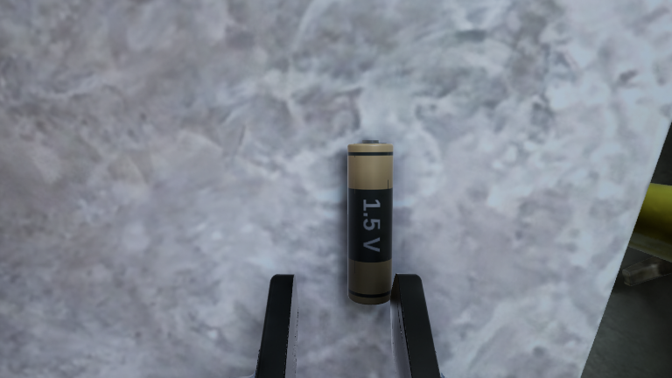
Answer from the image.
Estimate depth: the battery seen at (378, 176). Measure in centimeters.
Approximately 11.2 centimeters.

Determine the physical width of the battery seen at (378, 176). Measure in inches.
Approximately 0.5 inches.

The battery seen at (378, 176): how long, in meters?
Approximately 0.050 meters.

